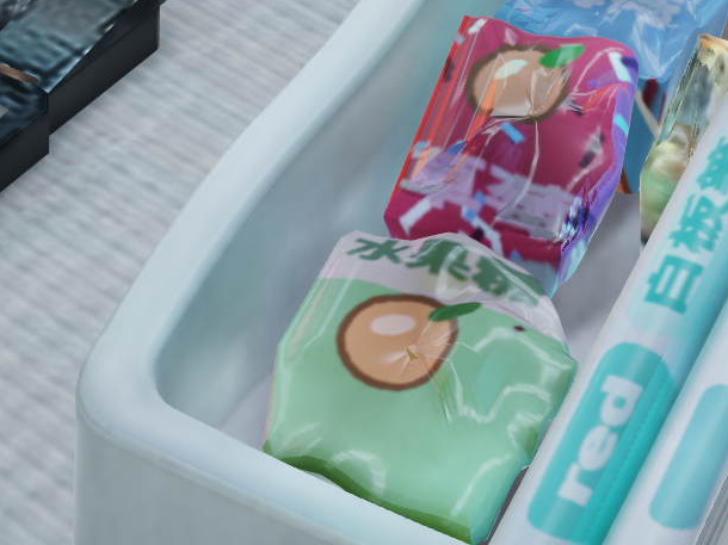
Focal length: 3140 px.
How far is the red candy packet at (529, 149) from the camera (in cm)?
51.6
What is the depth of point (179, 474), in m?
0.433
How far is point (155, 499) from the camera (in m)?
0.438
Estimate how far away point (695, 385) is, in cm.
45.1
